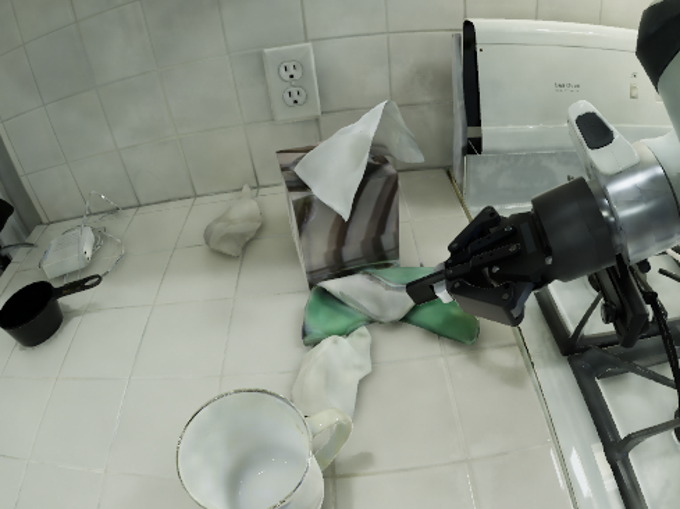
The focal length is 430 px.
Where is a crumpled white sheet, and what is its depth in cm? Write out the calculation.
Location: (337, 185)
Edges: (315, 196), (406, 125)
Span in the image = √((406 - 315)² + (196 - 125)²) = 115 px
Real span ≈ 10.7 cm
Distance = focal length × real span / span in the image = 430 × 10.7 / 115 = 40.0 cm
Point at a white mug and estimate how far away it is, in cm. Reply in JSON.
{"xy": [253, 479], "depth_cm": 31.3}
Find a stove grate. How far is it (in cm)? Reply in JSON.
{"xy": [647, 349], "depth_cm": 37.7}
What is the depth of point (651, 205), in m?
0.245
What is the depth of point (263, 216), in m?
0.609
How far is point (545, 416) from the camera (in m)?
0.347
